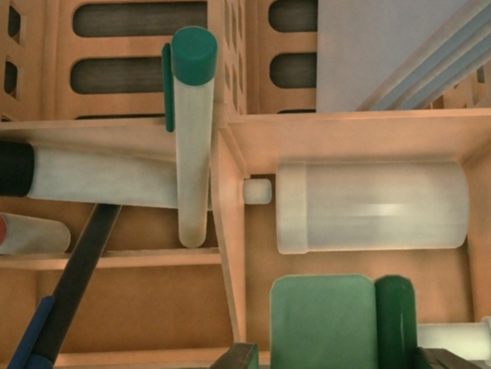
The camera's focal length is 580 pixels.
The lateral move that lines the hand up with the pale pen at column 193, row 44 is 2.9 cm to the left.
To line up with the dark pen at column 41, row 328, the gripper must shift left.
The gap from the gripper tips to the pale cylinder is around 7.3 cm.
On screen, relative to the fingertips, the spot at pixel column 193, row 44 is higher.
